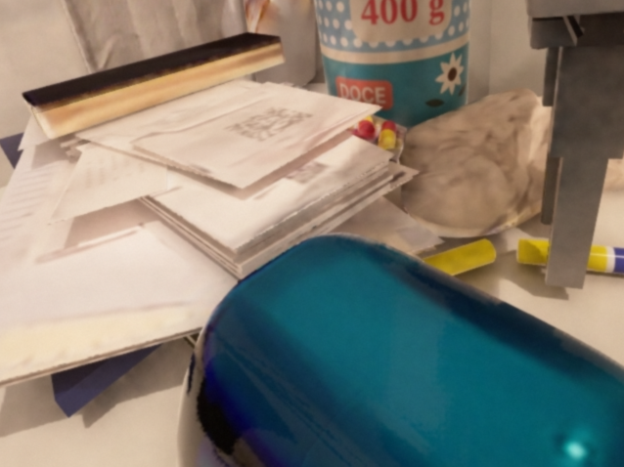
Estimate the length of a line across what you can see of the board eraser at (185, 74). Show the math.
True span ~ 13.9 cm
Edges: (32, 116), (283, 49)
Span in pixels = sqrt((283 - 32)**2 + (116 - 49)**2) = 260 px
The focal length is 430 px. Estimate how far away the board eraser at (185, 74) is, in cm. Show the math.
Depth = focal length * true span / span in pixels = 430 * 13.9 / 260 = 23.0 cm
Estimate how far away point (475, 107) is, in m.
0.246
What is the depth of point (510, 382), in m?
0.078
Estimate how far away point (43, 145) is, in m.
0.240
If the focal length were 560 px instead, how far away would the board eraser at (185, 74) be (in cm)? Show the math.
Depth = focal length * true span / span in pixels = 560 * 13.9 / 260 = 29.9 cm
